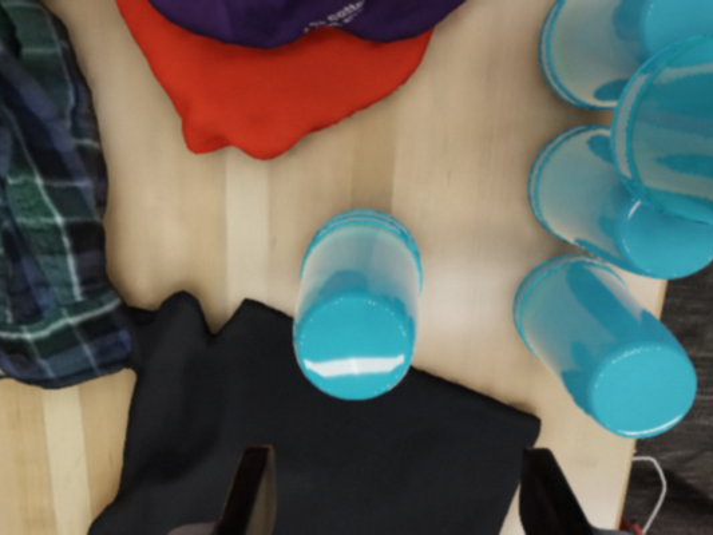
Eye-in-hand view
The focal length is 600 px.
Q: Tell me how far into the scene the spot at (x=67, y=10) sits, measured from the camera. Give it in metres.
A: Somewhere near 0.352 metres.
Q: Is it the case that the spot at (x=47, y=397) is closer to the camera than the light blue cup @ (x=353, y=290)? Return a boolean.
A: False
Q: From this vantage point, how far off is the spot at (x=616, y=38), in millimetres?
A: Approximately 251 millimetres.
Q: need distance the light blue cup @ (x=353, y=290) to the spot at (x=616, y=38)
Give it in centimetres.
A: They're about 15.5 centimetres apart.
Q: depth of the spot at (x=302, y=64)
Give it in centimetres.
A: Close to 33.1 centimetres.
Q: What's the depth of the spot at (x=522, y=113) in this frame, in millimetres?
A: It's roughly 358 millimetres from the lens.
